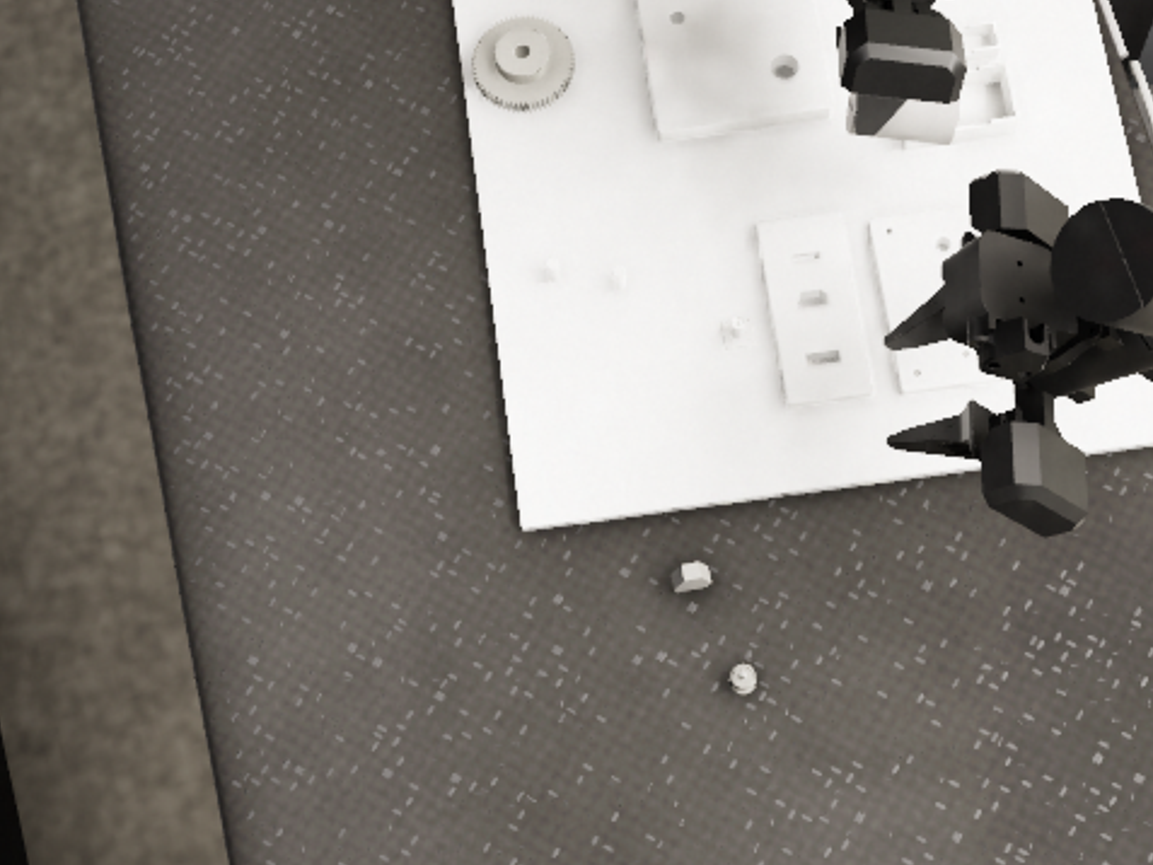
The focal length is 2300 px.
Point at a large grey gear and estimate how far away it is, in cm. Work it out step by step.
Pixel: (530, 51)
Edge pixels: (471, 64), (574, 64)
Size in the image = 574 - 471 = 103 px
True size ≈ 6.3 cm
Depth = focal length · true size / size in the image = 2300 · 6.3 / 103 = 140.7 cm
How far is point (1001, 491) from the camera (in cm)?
112.0
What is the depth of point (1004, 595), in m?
1.284
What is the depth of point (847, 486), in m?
1.313
